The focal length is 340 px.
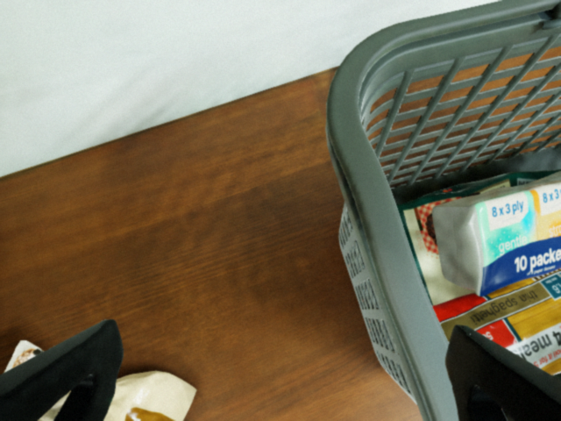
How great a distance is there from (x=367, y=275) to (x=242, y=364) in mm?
212

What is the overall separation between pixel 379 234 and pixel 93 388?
0.131m

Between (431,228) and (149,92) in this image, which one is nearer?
(431,228)

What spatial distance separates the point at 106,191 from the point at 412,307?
17.56 inches

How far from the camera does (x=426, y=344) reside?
6.00 inches

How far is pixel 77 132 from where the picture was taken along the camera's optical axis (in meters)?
0.458

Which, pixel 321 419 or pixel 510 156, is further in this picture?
pixel 510 156

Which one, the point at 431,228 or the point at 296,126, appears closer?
the point at 431,228

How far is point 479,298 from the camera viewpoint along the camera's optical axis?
29.6 cm

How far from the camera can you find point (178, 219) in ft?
1.514

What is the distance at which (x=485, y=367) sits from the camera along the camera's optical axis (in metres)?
0.076

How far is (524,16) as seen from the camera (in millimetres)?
222

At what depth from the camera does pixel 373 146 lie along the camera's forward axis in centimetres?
49.6

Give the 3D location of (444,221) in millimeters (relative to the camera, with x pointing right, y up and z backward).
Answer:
(138, -9, -284)

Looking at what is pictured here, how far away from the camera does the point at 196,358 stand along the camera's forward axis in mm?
408

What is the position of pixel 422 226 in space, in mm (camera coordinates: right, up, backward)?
(159, -18, -377)

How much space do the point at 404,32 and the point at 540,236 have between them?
0.638ft

